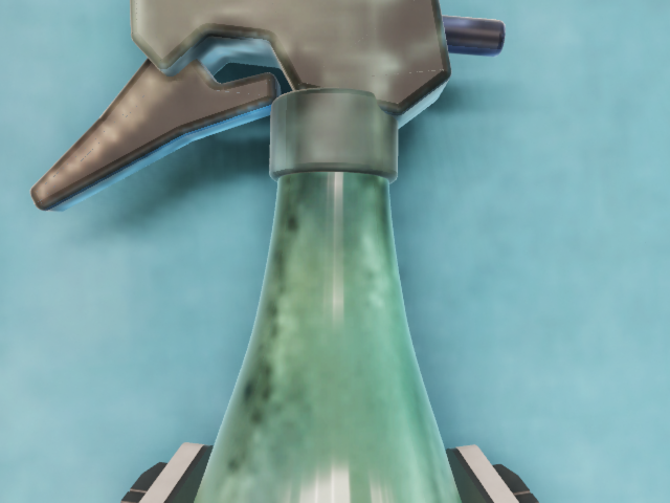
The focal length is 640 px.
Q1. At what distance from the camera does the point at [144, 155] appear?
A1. Roughly 13.9 centimetres.

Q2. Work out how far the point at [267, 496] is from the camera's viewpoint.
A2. The depth is 11.5 centimetres.

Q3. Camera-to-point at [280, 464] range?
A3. Around 11.6 centimetres.

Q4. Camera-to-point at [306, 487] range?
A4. The depth is 11.3 centimetres.

